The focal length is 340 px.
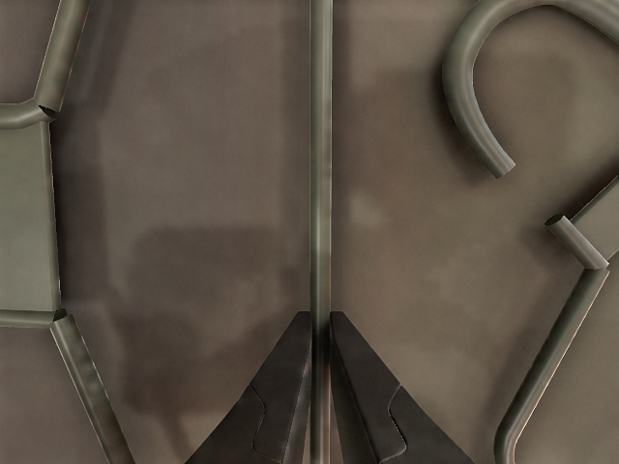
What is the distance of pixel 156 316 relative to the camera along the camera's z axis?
11.7cm

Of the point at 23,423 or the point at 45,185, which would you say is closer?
the point at 45,185

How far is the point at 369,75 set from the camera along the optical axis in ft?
0.373

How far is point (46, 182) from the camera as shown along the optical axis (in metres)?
0.095

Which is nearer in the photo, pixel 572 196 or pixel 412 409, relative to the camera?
pixel 412 409

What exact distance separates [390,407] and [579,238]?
8.8cm

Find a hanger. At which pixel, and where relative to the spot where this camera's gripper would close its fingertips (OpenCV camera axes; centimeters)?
[31,297], offset (-8.2, -1.0, -0.8)

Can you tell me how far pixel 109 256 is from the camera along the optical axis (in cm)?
11.4

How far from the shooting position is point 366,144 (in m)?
0.116

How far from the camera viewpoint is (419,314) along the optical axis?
0.123m

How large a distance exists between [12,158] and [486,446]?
18.0 cm

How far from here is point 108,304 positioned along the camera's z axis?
115 mm

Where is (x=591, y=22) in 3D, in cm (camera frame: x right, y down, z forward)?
(8.8, -6.5, 10.6)

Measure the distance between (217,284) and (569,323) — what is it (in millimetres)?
116

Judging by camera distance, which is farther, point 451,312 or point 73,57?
point 451,312

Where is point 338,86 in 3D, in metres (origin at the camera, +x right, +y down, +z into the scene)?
(0.010, -0.048, 0.113)

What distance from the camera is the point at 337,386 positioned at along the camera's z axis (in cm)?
8.6

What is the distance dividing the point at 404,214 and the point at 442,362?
5.6 cm
